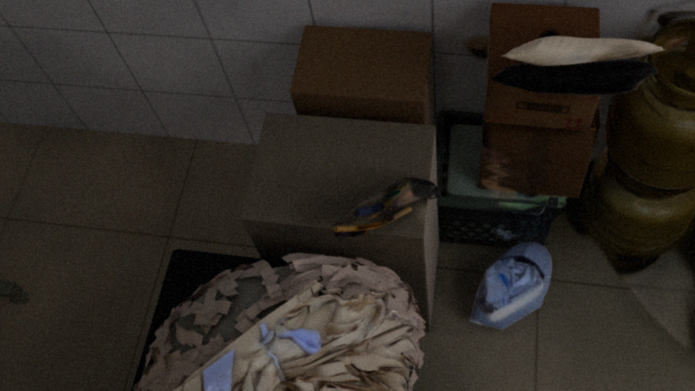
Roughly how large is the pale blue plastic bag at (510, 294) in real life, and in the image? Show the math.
True size: about 27.5 cm
Edge pixels: (497, 328), (531, 241)
Size in pixels = sqrt((531 - 497)^2 + (328 - 241)^2) = 93 px
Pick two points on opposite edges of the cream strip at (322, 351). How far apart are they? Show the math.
True size: about 17.6 cm
Edge pixels: (287, 370), (366, 328)
Size in pixels = sqrt((366 - 287)^2 + (370 - 328)^2) = 89 px
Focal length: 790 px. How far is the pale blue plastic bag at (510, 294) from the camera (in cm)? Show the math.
Depth = focal length * true size / size in pixels = 790 * 27.5 / 93 = 233.6 cm
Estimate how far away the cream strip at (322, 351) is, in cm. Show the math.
Depth = focal length * true size / size in pixels = 790 * 17.6 / 89 = 156.2 cm
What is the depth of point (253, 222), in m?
1.880
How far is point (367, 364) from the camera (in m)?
1.619
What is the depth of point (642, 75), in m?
1.631
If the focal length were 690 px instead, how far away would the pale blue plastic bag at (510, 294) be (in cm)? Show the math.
Depth = focal length * true size / size in pixels = 690 * 27.5 / 93 = 204.0 cm
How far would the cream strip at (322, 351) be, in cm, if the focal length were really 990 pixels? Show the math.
Depth = focal length * true size / size in pixels = 990 * 17.6 / 89 = 195.8 cm
